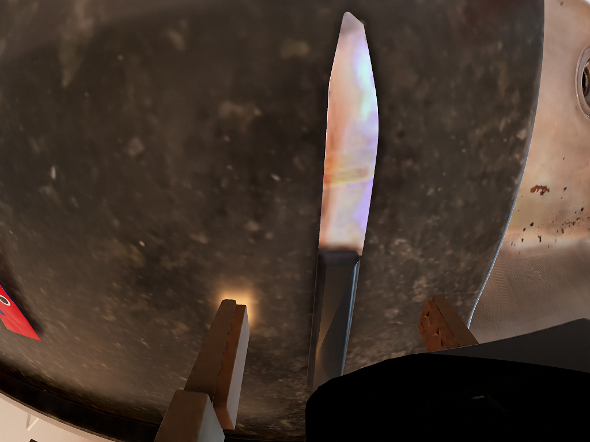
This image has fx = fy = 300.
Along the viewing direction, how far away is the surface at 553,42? Around 0.186 meters
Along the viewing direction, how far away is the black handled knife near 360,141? Around 0.080 meters
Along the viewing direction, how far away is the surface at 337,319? Around 0.108 meters
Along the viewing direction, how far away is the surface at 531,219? Around 0.279 meters
